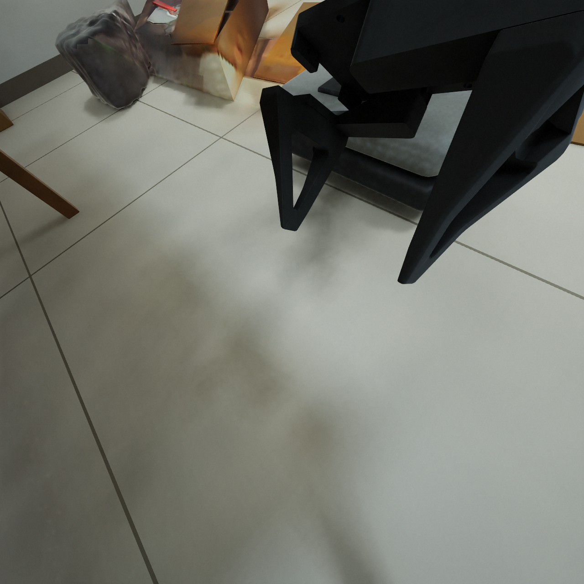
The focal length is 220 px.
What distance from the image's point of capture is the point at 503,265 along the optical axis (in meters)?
0.451

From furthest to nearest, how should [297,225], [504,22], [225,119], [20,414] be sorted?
[225,119] → [20,414] → [297,225] → [504,22]

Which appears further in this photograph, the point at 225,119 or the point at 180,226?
the point at 225,119

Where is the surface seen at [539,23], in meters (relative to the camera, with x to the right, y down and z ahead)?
(0.058, -0.063, 0.052)

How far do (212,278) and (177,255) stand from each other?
0.150m

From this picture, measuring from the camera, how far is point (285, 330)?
470 millimetres

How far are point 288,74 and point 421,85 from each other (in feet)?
4.295

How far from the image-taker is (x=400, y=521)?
312 millimetres

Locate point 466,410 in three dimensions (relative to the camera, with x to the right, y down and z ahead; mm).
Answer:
(280, 190, 356)

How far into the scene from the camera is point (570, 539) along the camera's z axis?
0.279 meters

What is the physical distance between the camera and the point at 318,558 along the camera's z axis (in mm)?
310

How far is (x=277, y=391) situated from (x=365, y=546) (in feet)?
0.776

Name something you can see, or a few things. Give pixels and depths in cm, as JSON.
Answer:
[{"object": "dark grey sack", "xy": [92, 55], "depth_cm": 100.3}]

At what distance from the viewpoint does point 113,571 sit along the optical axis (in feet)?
1.120

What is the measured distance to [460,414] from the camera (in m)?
0.354

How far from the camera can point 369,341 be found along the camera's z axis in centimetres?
42.9

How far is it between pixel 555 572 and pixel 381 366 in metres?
0.292
